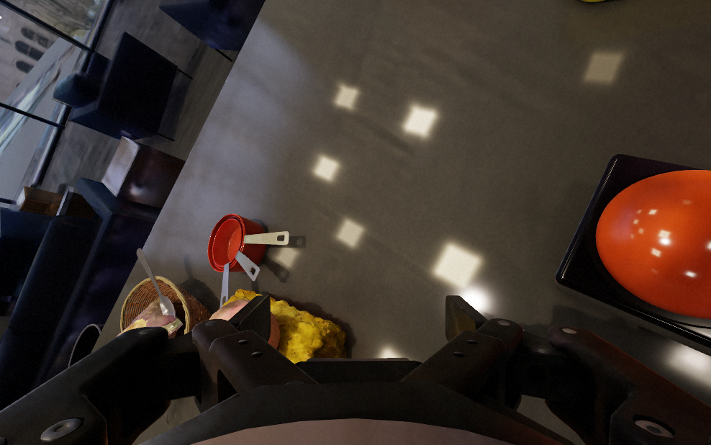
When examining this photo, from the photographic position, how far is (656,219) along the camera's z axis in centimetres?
16.3

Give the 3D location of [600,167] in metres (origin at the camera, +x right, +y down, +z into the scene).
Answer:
(0.225, -0.050, 0.273)

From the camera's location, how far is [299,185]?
48.3cm

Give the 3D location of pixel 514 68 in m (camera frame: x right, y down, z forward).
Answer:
(0.180, -0.174, 0.337)

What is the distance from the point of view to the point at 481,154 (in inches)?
13.18

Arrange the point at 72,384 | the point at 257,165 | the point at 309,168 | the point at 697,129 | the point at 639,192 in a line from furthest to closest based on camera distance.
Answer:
1. the point at 257,165
2. the point at 309,168
3. the point at 697,129
4. the point at 639,192
5. the point at 72,384

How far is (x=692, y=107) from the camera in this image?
248mm

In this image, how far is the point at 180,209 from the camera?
0.67 metres

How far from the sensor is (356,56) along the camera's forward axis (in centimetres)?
48.1

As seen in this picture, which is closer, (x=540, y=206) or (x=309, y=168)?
(x=540, y=206)

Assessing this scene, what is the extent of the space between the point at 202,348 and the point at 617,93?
0.38 metres

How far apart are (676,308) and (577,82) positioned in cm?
23.7

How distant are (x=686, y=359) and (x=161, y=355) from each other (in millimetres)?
333

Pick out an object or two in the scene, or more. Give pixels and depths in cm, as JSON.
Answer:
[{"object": "red measuring cups", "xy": [250, 245], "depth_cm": 46.0}, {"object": "steel spoon", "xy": [165, 308], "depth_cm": 51.0}, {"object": "measuring cup", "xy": [227, 240], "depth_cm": 51.4}]

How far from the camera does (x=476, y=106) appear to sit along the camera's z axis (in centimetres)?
35.1

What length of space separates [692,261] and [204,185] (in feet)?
2.30

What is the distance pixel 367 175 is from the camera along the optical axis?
0.41 meters

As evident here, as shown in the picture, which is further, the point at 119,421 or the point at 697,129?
the point at 697,129
